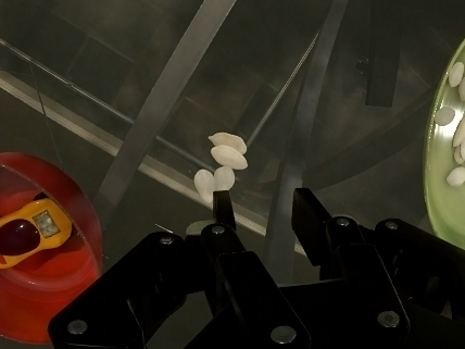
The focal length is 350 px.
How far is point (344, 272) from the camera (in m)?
0.088
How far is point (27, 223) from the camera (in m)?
0.181
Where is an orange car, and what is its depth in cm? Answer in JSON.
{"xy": [28, 226], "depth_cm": 18.0}
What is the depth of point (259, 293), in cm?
7.9
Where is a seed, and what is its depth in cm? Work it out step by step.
Location: (205, 190)
Opposite edges: (205, 169), (205, 201)
Apparent size = 201 - 169 = 32 px
Physical size ~ 1.9 cm
Depth = focal length * physical size / apparent size = 350 * 1.9 / 32 = 20.8 cm
